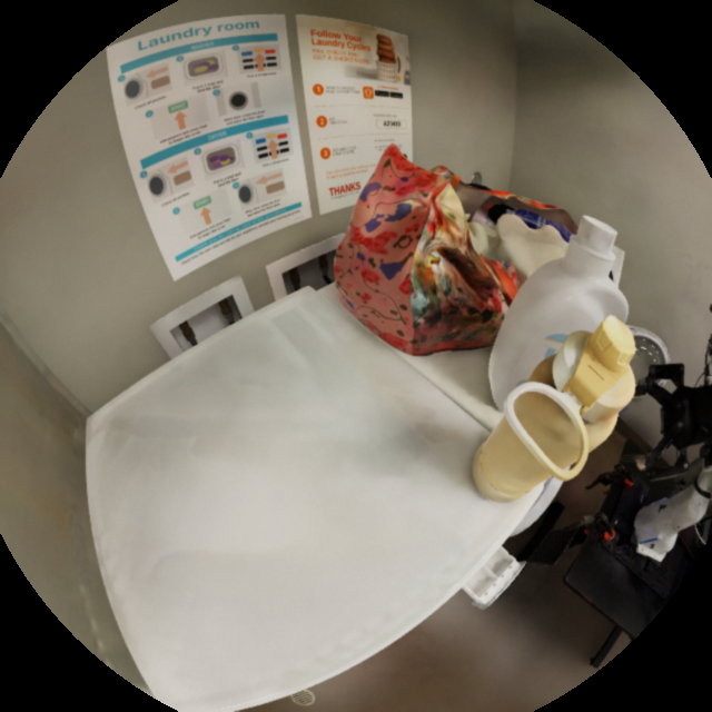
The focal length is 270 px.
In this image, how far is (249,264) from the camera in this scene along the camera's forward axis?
2.141 ft

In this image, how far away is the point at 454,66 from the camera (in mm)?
574

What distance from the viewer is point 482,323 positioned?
0.428 meters

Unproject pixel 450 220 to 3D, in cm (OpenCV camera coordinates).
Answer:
(13.1, -18.9, 33.5)

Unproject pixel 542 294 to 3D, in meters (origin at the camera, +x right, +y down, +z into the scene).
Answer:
(0.211, -0.070, 0.255)

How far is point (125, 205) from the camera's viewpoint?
358 millimetres

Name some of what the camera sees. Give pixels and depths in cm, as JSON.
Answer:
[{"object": "yellow water bottle", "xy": [556, 429], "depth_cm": 15.5}, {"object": "red patterned bag", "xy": [396, 254], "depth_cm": 36.1}]

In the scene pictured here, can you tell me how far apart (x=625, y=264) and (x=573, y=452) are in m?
1.621

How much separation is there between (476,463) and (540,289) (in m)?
0.226

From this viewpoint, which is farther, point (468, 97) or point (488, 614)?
point (488, 614)

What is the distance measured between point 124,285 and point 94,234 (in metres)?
0.144

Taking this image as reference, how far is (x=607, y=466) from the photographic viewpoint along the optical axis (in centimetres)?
118.2

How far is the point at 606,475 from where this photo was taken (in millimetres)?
591

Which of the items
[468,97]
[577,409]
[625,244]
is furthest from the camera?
[625,244]

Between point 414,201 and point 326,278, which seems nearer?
point 414,201

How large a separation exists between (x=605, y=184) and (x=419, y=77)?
1.105m

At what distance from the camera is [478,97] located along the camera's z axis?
2.416ft

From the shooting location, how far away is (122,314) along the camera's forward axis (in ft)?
1.559
